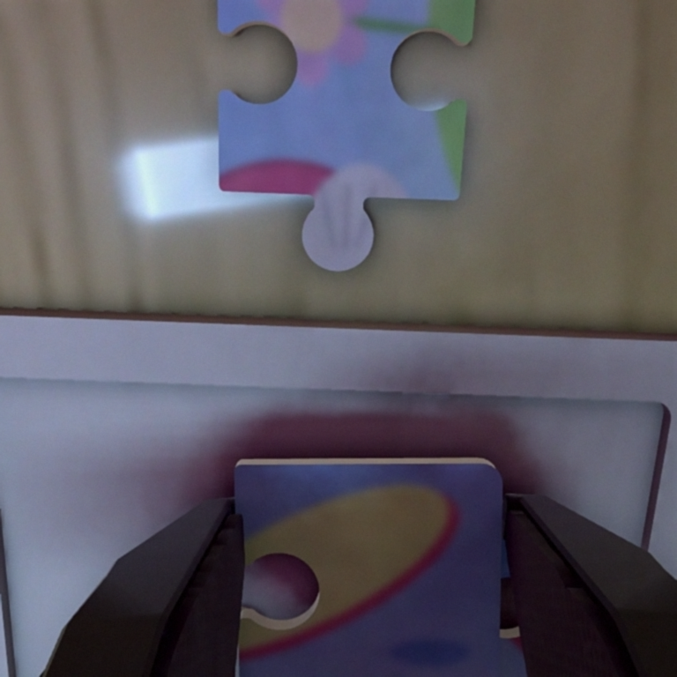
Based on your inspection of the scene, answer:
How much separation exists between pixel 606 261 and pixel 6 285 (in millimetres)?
80

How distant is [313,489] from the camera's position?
0.077 meters

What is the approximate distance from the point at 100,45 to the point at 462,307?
56mm

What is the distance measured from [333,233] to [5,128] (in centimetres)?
4.3

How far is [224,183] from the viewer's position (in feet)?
0.279

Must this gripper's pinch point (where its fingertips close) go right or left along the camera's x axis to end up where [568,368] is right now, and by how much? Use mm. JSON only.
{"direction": "right", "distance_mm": 26}

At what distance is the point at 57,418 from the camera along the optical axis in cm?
9.3

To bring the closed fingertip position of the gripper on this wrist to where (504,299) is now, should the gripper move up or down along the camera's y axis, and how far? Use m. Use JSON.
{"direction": "up", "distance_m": 0.024}

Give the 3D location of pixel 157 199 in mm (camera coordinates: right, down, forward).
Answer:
(-23, -18, 88)

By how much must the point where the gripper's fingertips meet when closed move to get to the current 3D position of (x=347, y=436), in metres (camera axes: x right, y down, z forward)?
(-0.002, -0.005, 0.013)

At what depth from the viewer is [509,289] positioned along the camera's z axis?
0.091 metres

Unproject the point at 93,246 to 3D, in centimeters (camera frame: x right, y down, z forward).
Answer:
(-3.2, -1.2, 9.0)

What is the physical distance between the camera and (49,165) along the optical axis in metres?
0.087

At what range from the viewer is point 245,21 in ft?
0.263

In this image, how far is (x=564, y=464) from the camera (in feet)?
0.310

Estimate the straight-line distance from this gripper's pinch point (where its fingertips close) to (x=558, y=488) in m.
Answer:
0.032

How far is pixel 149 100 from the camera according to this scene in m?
0.085

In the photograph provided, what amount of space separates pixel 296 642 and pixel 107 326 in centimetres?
4.5

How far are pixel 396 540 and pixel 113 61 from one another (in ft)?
0.220

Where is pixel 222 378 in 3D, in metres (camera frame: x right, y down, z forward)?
(-0.015, 0.005, 0.089)

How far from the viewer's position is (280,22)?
0.263 ft

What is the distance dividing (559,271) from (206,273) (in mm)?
47
